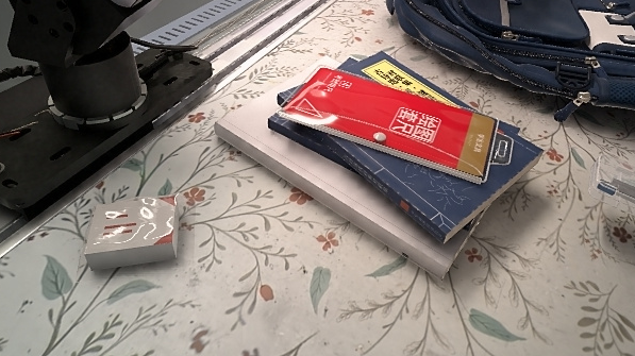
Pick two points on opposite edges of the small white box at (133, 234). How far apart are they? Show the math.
Real size ≈ 4.9 cm
Edge pixels: (128, 198), (139, 273)
Apparent size = √((139 - 128)² + (273 - 198)²) = 76 px
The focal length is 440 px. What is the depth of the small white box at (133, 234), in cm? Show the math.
Distance from the camera = focal length × real size / apparent size = 440 × 4.9 / 76 = 28.4 cm
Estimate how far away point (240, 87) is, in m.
0.439
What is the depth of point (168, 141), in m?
0.368
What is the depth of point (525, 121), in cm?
45.1
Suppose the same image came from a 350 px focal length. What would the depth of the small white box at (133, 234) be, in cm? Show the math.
Distance from the camera = focal length × real size / apparent size = 350 × 4.9 / 76 = 22.6 cm
